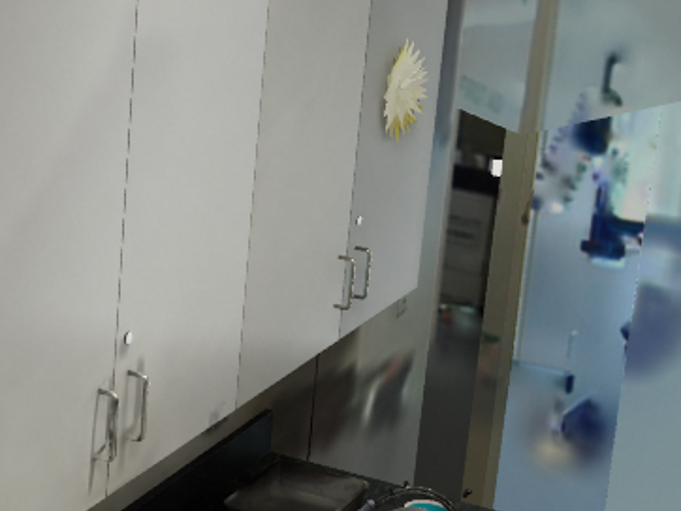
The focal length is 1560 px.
Q: ok so the point at [14, 271] and the point at [196, 81], which one is further away from the camera in this shot
A: The point at [196, 81], by depth.
Q: Along the viewing direction, how far away is the point at [253, 256] (m)? Round it.
A: Roughly 2.6 m from the viewpoint.
Q: Of the point at [183, 62] and the point at [313, 175], which has the smaller depth?
A: The nearer one is the point at [183, 62].
Q: Along the viewing direction, how far away is the point at [19, 463] (m)? Round it.
A: The depth is 2.0 m.
Q: What's the z-distance of the point at [98, 124] from the camera (m)? Round it.
A: Its depth is about 2.0 m.
